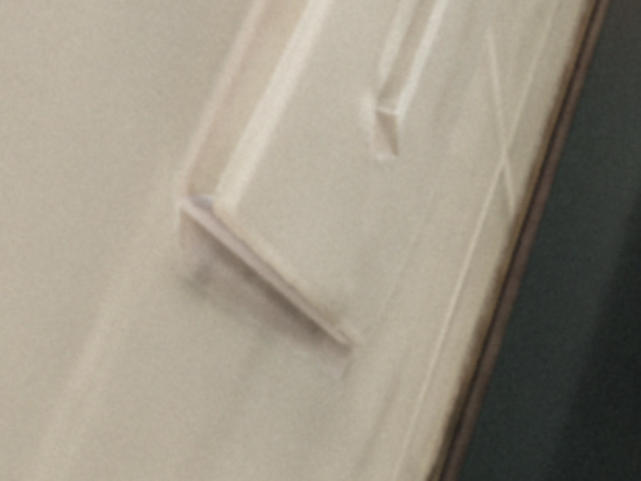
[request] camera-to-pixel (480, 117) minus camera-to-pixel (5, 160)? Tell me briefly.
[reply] Just about 22.5 centimeters.
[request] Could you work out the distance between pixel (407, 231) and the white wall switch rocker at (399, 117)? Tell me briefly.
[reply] Around 5.7 centimeters, point to point.
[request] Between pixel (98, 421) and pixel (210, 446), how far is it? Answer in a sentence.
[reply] They're about 4.6 centimeters apart.
